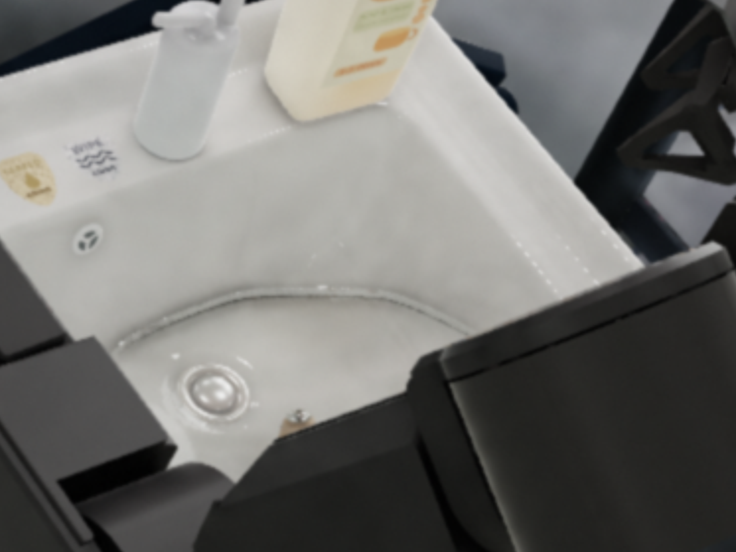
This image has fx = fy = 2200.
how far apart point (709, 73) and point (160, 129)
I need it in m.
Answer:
~0.41 meters.
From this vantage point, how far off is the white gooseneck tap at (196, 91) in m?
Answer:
~1.57 meters.
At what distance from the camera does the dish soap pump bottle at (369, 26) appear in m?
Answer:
~1.62 meters.
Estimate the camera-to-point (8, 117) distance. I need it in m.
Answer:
~1.58 meters.
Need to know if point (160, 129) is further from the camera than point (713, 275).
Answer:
Yes.
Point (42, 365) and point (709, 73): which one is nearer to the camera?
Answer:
Point (42, 365).
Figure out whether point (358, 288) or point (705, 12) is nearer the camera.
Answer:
Point (705, 12).
